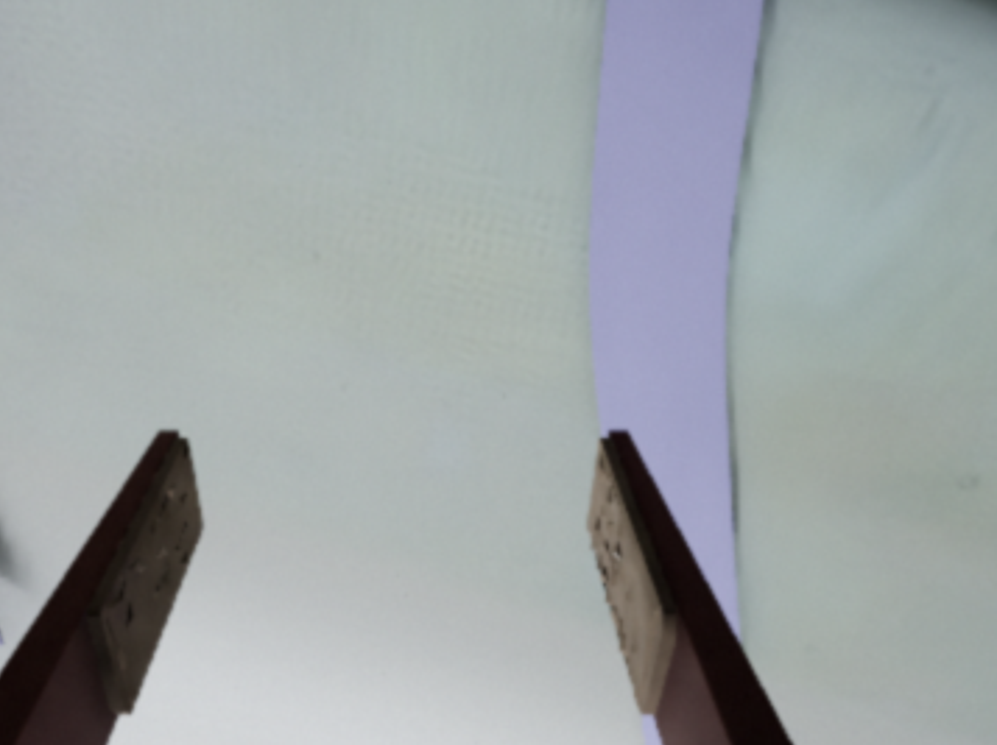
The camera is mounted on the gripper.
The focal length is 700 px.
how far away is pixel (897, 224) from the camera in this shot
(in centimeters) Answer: 19.2cm
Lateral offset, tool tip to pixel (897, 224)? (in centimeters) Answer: 13.5cm right
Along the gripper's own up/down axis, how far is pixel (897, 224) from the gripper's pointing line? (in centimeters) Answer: 2.5cm up
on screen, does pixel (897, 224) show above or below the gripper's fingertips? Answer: above
